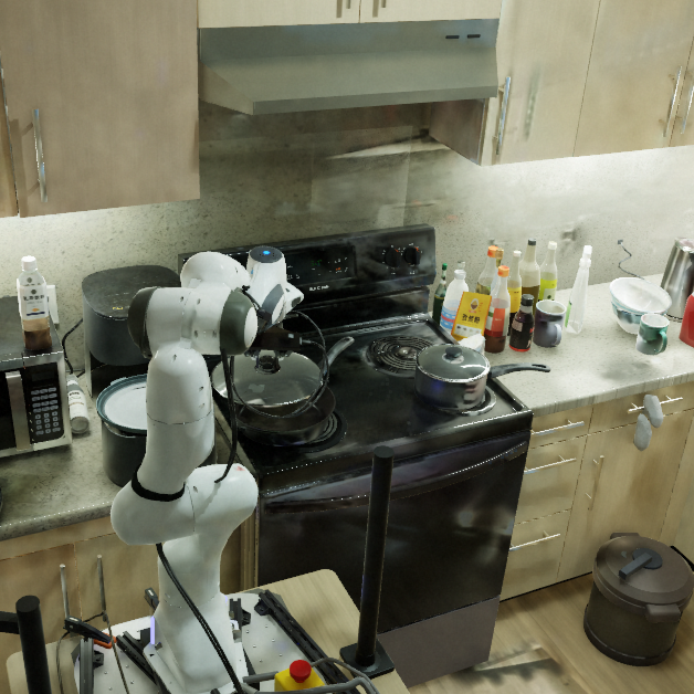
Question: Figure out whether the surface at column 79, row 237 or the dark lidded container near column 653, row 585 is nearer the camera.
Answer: surface at column 79, row 237

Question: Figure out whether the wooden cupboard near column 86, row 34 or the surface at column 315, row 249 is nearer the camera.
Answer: wooden cupboard near column 86, row 34

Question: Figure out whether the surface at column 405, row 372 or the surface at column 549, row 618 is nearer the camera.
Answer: surface at column 405, row 372

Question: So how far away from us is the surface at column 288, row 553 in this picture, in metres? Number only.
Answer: 2.30

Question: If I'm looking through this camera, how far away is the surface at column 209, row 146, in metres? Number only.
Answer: 2.45

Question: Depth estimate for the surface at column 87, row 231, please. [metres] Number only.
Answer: 2.43

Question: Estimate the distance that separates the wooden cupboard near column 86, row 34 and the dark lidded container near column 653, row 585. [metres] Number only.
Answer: 2.17

